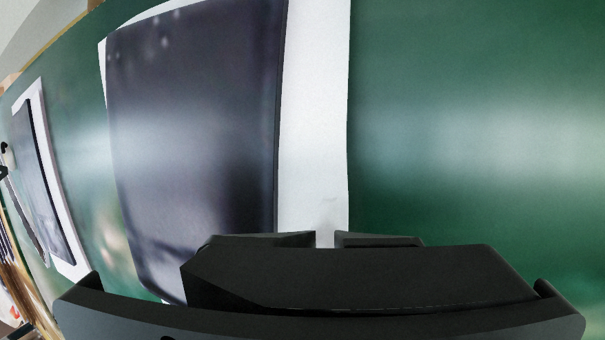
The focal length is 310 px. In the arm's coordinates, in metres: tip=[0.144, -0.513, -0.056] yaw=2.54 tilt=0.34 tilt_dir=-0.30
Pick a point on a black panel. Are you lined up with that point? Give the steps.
Black panel: pixel (231, 47)
Spot straight below the gripper: (336, 229)
Error right in the picture: about -0.050 m
Error up in the picture: about 0.091 m
Picture right, in the arm's axes = (cos(yaw), sin(yaw)) = (cos(2.54), sin(2.54)) = (-0.824, 0.566)
Picture up, in the arm's axes = (-sin(yaw), cos(yaw)) = (-0.566, -0.824)
Move = error right * picture right + error up * picture up = -0.050 * (-0.824, 0.566) + 0.091 * (-0.566, -0.824) = (-0.010, -0.103) m
New position = tip + move = (0.144, -0.513) + (-0.010, -0.103) = (0.134, -0.616) m
Distance to move = sqrt((-0.010)^2 + (-0.103)^2) = 0.103 m
Lined up (within 0.02 m)? 0.103 >= 0.02, so no
